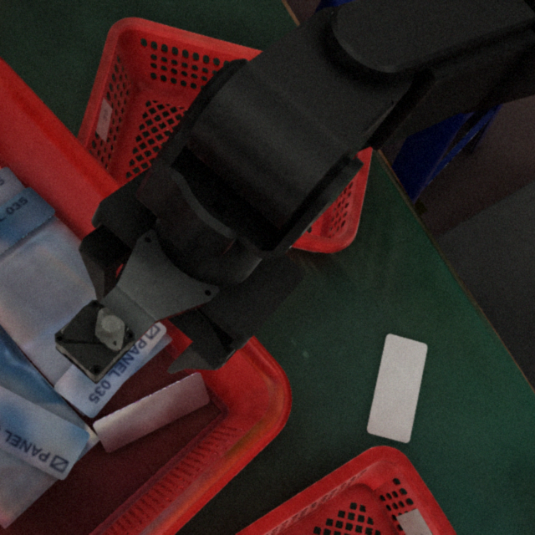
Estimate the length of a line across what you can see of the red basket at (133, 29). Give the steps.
Actual span ≈ 9.1 cm
Opposite edges: (107, 36), (184, 111)
Span in pixels = √((184 − 107)² + (111 − 36)²) = 107 px
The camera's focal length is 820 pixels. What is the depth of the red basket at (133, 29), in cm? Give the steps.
Depth = focal length × actual span / span in pixels = 820 × 9.1 / 107 = 69.7 cm
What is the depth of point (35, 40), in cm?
68.5
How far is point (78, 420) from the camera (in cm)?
57.3
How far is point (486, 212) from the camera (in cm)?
128.0
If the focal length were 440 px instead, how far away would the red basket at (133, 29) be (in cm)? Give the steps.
Depth = focal length × actual span / span in pixels = 440 × 9.1 / 107 = 37.4 cm
